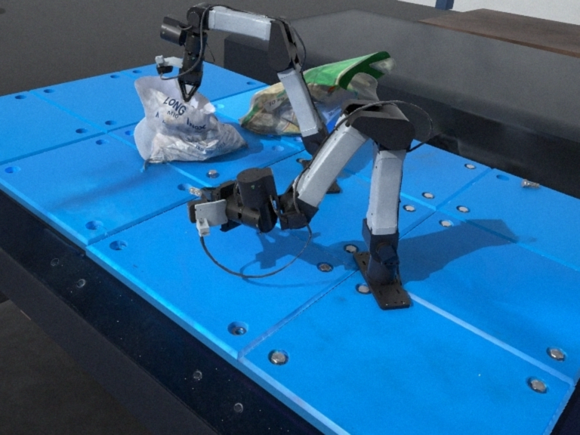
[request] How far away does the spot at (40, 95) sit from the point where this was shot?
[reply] About 2.06 m.
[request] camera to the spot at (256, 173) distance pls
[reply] About 1.09 m.
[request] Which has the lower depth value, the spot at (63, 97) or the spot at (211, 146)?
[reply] The spot at (211, 146).
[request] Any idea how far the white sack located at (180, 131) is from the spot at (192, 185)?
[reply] About 0.17 m.
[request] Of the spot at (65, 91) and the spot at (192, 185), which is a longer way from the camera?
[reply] The spot at (65, 91).
